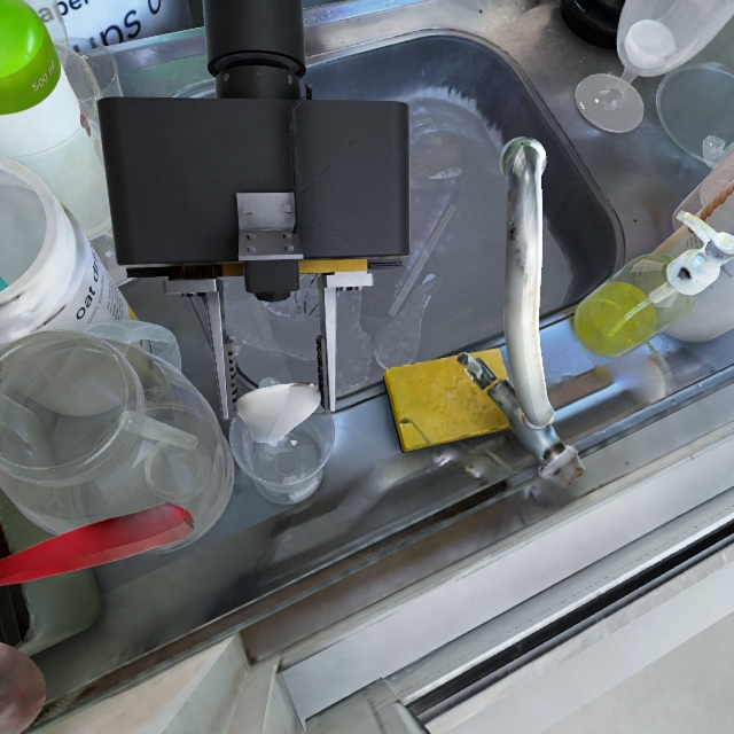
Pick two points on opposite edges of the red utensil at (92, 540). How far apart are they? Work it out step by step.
Real size ≈ 2.2 cm
Edges: (88, 524), (100, 564)
Size in the image = √((100 − 88)² + (564 − 524)²) = 42 px
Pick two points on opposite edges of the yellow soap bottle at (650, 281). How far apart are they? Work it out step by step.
Real size ≈ 6.2 cm
Edges: (630, 260), (683, 318)
Size in the image = √((683 − 630)² + (318 − 260)²) = 79 px
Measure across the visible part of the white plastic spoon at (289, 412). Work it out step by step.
Real size ≈ 4.3 cm
Edges: (244, 422), (317, 407)
Size in the image = √((317 − 244)² + (422 − 407)²) = 75 px
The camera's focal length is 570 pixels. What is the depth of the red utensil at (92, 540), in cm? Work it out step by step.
Depth = focal length × real size ÷ size in the image = 570 × 2.2 ÷ 42 = 29.9 cm
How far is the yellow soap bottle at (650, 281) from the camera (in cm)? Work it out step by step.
Depth = focal length × real size ÷ size in the image = 570 × 6.2 ÷ 79 = 44.7 cm
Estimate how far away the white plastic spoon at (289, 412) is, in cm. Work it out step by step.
Depth = focal length × real size ÷ size in the image = 570 × 4.3 ÷ 75 = 32.7 cm
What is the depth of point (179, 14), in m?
0.696
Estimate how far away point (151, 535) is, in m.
0.279
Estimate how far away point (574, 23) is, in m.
0.657
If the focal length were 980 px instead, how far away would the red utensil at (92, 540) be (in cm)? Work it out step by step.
Depth = focal length × real size ÷ size in the image = 980 × 2.2 ÷ 42 = 51.3 cm
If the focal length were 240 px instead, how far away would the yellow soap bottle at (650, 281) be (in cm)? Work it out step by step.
Depth = focal length × real size ÷ size in the image = 240 × 6.2 ÷ 79 = 18.8 cm
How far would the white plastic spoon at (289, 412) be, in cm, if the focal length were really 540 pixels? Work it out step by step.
Depth = focal length × real size ÷ size in the image = 540 × 4.3 ÷ 75 = 31.0 cm
